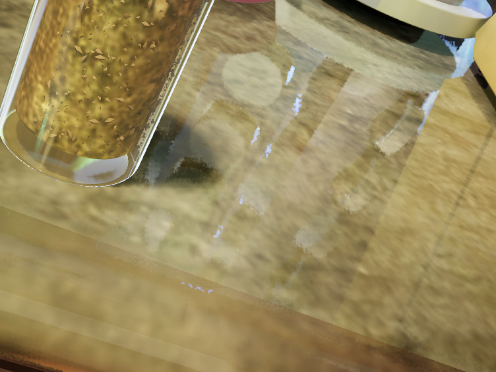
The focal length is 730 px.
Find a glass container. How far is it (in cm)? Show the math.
Pixel: (77, 57)
Edge pixels: (33, 0), (183, 69)
Size in the image = √((183 - 33)² + (69 - 0)²) = 165 px
True size ≈ 4.1 cm
Depth = focal length × true size / size in the image = 730 × 4.1 / 165 = 18.1 cm
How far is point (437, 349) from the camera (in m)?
0.219
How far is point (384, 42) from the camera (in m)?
0.458
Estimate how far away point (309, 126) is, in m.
0.306
